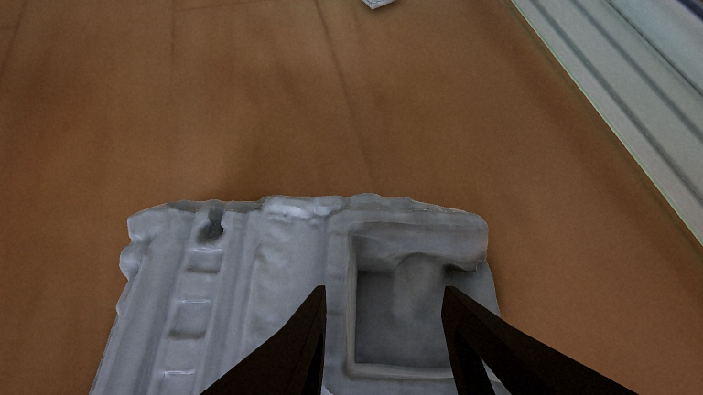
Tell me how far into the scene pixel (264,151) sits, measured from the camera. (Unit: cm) 27cm
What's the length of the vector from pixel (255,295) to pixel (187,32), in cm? 32cm
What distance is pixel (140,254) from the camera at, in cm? 14cm
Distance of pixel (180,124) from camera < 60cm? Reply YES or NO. YES
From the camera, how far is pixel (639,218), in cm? 25cm
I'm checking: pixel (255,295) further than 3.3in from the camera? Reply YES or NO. YES
